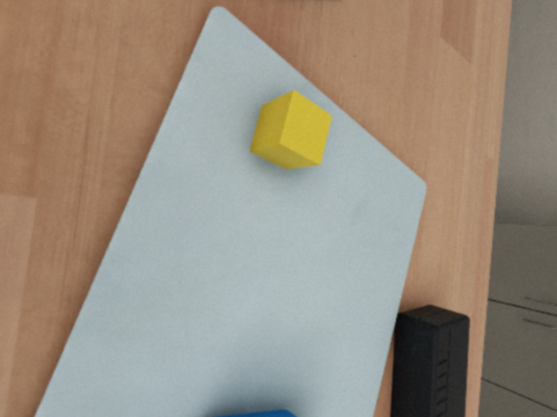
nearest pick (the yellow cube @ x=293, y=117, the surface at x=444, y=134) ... The yellow cube @ x=293, y=117.
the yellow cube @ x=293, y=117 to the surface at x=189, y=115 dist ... 4.3 cm.
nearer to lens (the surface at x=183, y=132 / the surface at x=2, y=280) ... The surface at x=2, y=280.
